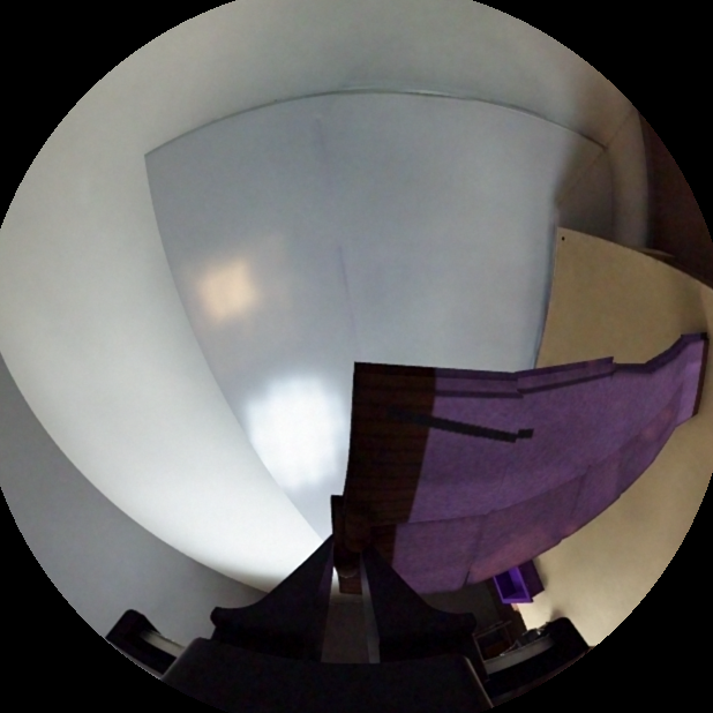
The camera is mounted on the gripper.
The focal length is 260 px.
What is the true 3D distance from the purple cloth at (533, 482) to point (444, 418)?
A. 3.1 cm B. 4.9 cm C. 7.8 cm D. 2.0 cm
-> C. 7.8 cm
Which has more distance from the camera: point (135, 433) or point (368, 443)?
A. point (368, 443) B. point (135, 433)
-> B. point (135, 433)
What's the range from the camera to the purple cloth at (533, 482)?
A. 11.0 cm B. 5.1 cm
-> A. 11.0 cm
Depth reading at point (377, 265)?
A. 40.6 cm B. 22.9 cm
-> A. 40.6 cm
Estimate the extra distance from the camera to point (241, 547) compared with point (163, 204).
A. 61.5 cm B. 132.2 cm C. 28.7 cm
-> A. 61.5 cm
Point (444, 418) is how far from the camera?
A. 10.1 cm B. 4.8 cm
-> A. 10.1 cm
Range to point (128, 299)?
A. 34.3 cm B. 18.0 cm
-> A. 34.3 cm
What is the true 3D distance from point (241, 547) to point (377, 265)?
A. 128.4 cm B. 276.4 cm C. 595.0 cm
-> A. 128.4 cm
